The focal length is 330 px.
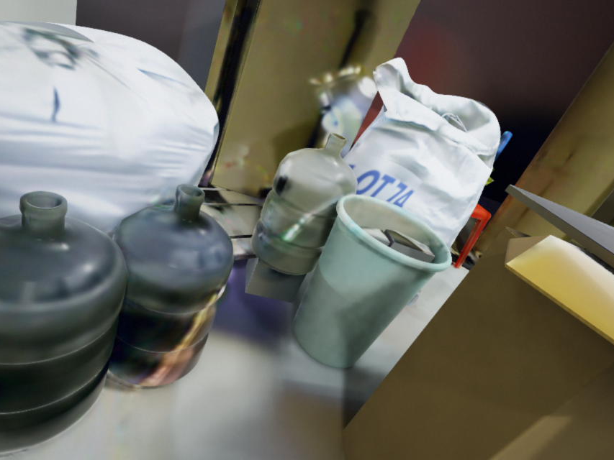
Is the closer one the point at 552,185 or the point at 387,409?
the point at 387,409

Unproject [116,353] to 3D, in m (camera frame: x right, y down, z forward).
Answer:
(-0.441, 0.285, 0.759)

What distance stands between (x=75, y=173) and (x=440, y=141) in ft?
3.480

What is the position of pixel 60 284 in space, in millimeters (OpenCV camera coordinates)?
(-383, 86, 508)

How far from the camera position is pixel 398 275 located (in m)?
0.887

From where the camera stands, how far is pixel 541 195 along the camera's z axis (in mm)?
1911

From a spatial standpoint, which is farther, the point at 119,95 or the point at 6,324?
the point at 119,95

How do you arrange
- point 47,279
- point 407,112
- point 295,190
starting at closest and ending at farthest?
point 47,279, point 295,190, point 407,112

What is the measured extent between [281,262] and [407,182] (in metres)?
0.514

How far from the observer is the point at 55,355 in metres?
0.537

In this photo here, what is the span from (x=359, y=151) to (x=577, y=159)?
1.323 m

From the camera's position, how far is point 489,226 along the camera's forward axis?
2.188 meters

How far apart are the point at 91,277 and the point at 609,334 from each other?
0.690m

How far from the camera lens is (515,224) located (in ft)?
6.625

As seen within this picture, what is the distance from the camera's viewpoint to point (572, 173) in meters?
1.809

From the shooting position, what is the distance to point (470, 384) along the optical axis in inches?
22.62

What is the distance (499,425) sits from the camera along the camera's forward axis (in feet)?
1.652
